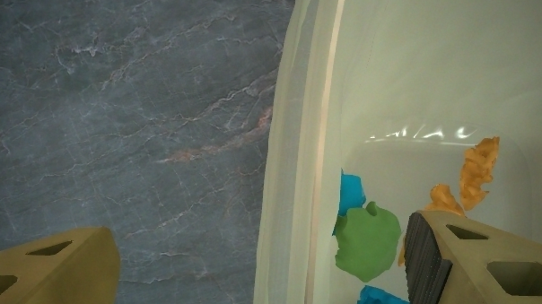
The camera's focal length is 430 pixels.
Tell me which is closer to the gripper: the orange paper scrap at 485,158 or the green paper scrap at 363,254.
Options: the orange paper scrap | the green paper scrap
the green paper scrap
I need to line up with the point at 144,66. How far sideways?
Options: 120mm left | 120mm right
120mm left
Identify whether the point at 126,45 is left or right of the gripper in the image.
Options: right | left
left
